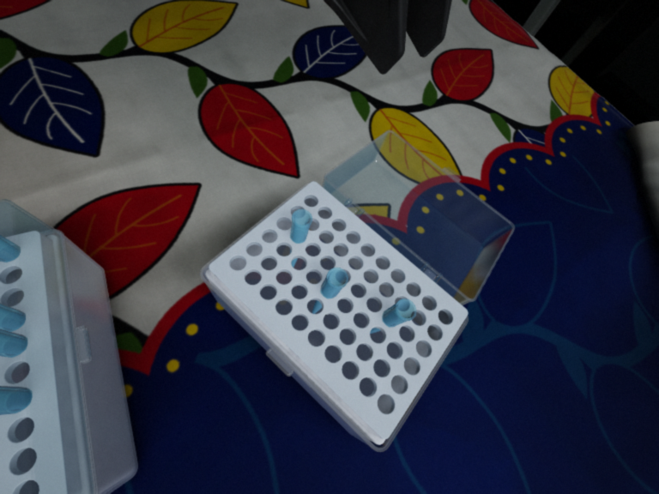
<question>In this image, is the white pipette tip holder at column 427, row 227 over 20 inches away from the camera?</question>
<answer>No</answer>
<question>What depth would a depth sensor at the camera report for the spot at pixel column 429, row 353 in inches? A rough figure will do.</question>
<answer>About 6 inches</answer>
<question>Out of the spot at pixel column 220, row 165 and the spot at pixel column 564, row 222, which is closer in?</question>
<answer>The spot at pixel column 220, row 165</answer>
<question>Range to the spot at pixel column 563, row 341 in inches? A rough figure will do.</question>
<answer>About 9 inches</answer>
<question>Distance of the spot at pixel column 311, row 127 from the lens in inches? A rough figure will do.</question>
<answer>About 11 inches</answer>
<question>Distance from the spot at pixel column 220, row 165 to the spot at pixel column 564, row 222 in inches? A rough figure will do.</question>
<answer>About 12 inches</answer>
